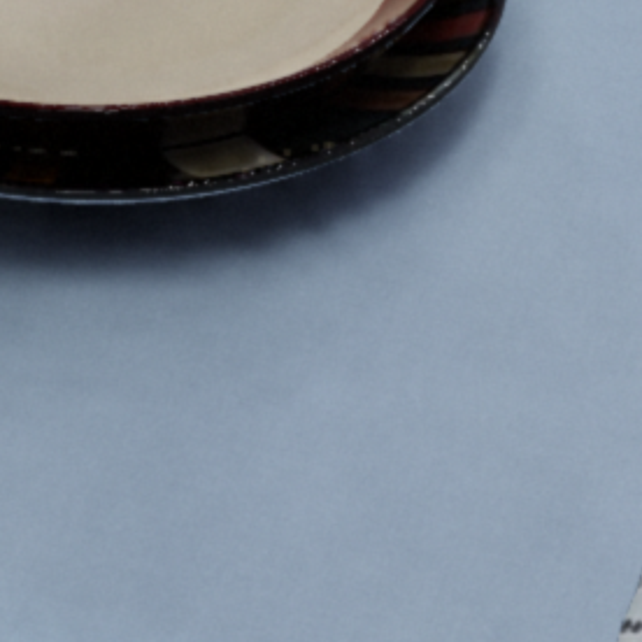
camera range to point (147, 168) = 57.5cm
Distance (point (303, 289), point (464, 603)) = 10.8cm
est. distance point (147, 168) to point (103, 573) = 11.5cm
point (368, 464) distance from viewpoint = 53.3cm
